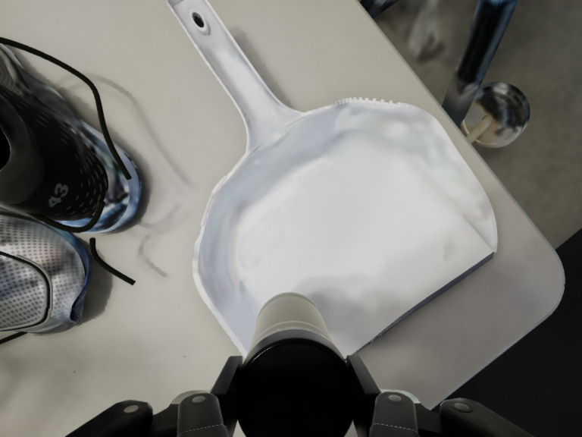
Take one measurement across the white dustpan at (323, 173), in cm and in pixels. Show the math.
True size ~ 20.6 cm
Edge pixels: (216, 184), (464, 160)
Size in pixels = sqrt((464 - 216)**2 + (184 - 160)**2) = 249 px
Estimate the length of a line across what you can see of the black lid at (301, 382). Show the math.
True size ~ 4.7 cm
Edge pixels: (237, 382), (352, 382)
Size in pixels = 352 - 237 = 115 px
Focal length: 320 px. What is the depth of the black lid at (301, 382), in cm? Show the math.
Depth = focal length * true size / size in pixels = 320 * 4.7 / 115 = 13.1 cm
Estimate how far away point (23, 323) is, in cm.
25.4
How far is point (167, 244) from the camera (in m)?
0.302
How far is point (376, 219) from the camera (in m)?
0.301
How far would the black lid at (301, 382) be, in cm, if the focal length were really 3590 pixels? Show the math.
Depth = focal length * true size / size in pixels = 3590 * 4.7 / 115 = 146.7 cm
